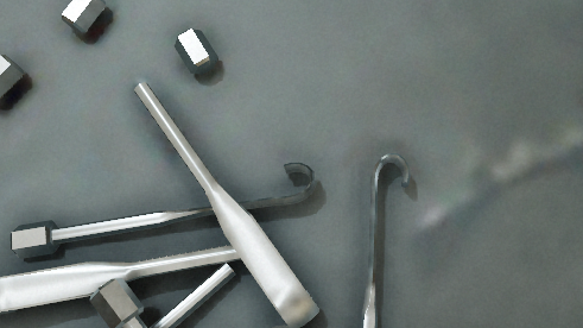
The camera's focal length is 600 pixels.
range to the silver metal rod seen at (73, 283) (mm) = 191
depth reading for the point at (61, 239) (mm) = 200
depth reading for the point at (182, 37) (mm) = 209
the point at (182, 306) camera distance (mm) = 192
